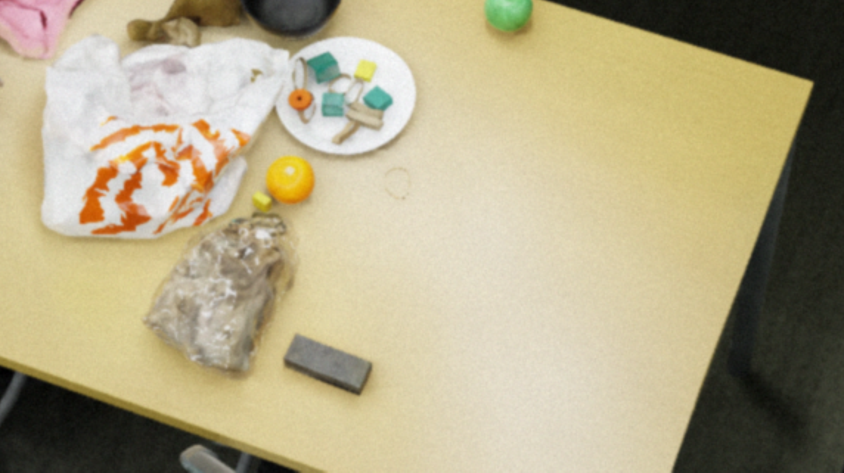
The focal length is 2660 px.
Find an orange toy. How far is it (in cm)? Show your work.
Position in the image: (288, 171)
Opposite edges: (265, 180), (315, 180)
Size in pixels = 315 - 265 = 50 px
Physical size: about 7.7 cm
Distance = focal length * physical size / size in pixels = 2660 * 7.7 / 50 = 409.6 cm
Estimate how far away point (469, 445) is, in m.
3.902
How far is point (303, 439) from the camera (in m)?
3.910
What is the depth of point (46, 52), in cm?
430.4
